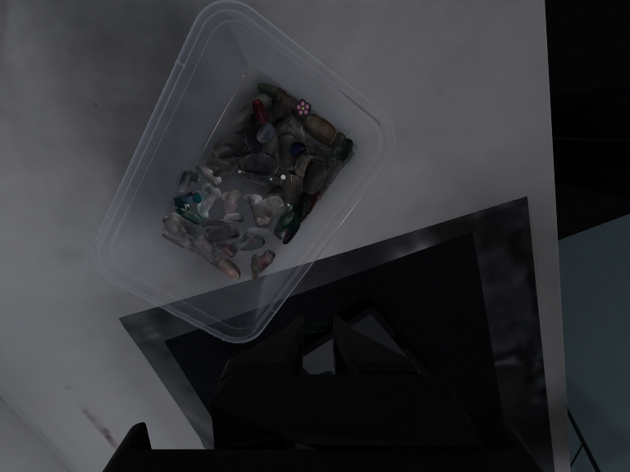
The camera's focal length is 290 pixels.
- Distance (the point at (x=537, y=57), the point at (x=326, y=157)) (centimeters): 14.5
- dist the point at (x=121, y=161) to the point at (x=262, y=412) (centimeters): 19.9
- measured distance the point at (x=62, y=152) to the point at (x=111, y=18) (centimeters): 9.4
